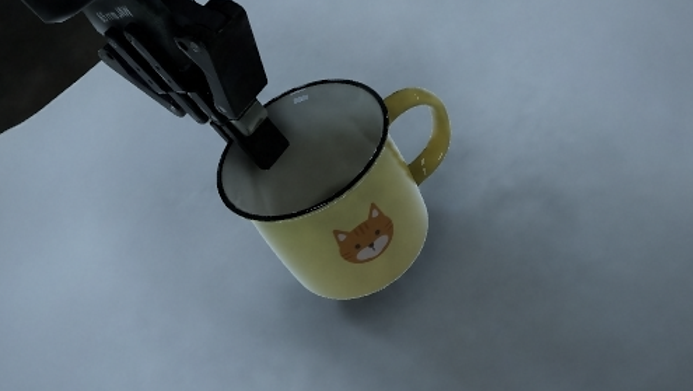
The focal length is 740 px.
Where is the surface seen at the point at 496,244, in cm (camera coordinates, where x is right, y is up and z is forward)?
(8.4, -2.7, 41.2)

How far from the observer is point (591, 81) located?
1.498 ft

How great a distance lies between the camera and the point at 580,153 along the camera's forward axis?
42.5cm

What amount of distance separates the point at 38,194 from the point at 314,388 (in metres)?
0.412

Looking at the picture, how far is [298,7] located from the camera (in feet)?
2.287

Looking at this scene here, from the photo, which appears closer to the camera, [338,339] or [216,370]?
[338,339]

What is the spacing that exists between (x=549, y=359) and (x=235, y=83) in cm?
19.9

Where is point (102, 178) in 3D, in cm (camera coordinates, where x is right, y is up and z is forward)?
(-21.6, 1.5, 66.2)

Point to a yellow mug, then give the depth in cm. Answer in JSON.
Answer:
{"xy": [338, 222], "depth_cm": 35.9}

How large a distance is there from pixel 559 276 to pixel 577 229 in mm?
31

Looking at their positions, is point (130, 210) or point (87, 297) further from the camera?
point (130, 210)

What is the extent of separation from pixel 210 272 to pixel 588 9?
0.318 m

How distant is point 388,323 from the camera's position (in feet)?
1.354

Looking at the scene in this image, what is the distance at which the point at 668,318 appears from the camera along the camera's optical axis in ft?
1.110

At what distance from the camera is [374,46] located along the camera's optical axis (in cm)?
59.5

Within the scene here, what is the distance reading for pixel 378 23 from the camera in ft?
2.017

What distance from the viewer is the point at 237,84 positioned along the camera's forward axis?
0.348m
